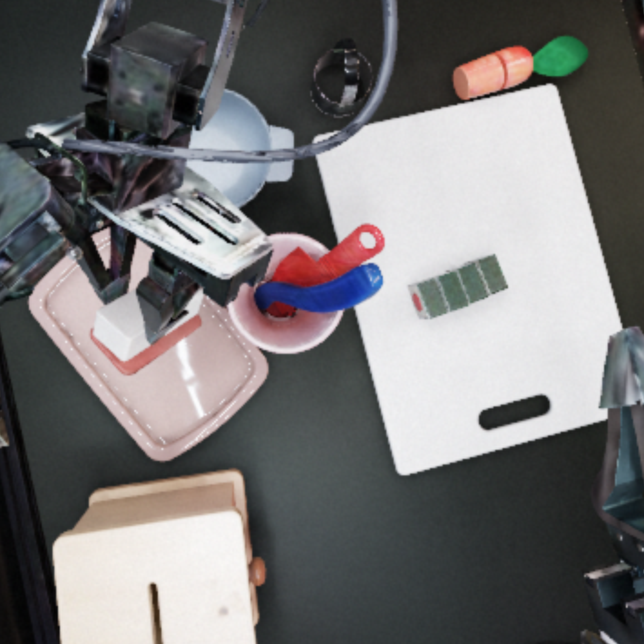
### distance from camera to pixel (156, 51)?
21.6cm

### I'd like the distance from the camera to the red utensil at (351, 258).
42.6cm

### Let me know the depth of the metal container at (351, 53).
48.4cm

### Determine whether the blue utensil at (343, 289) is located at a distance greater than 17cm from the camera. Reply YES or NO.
YES

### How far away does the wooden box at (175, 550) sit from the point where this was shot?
45.1cm

